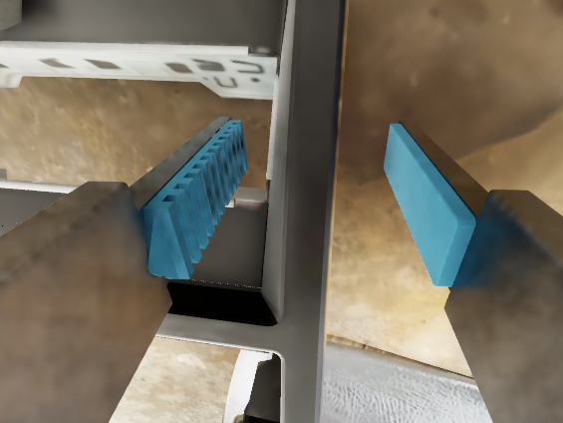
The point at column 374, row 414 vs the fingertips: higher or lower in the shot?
Lower

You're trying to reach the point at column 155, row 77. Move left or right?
Left

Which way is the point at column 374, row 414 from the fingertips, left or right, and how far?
Right: 4.9 centimetres

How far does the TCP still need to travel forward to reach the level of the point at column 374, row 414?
2.2 centimetres

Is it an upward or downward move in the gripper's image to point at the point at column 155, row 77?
Up

